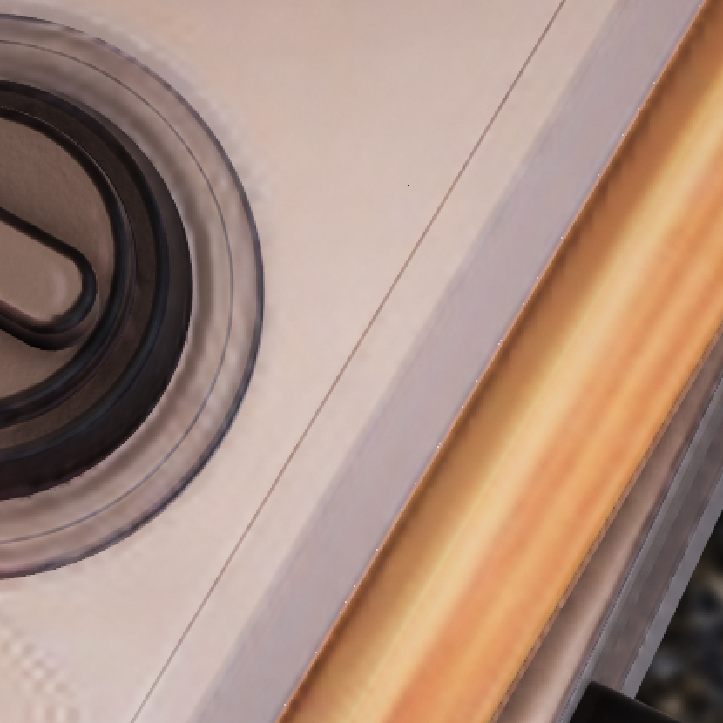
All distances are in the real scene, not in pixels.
Going straight from the point at x=218, y=171 to the point at x=279, y=641 covers 4.0 centimeters.
The real-world distance between the point at x=556, y=692 and the point at x=615, y=269 is approximately 3.9 centimeters.
The z-distance from the camera to the point at x=33, y=722 is 50.6 centimeters.
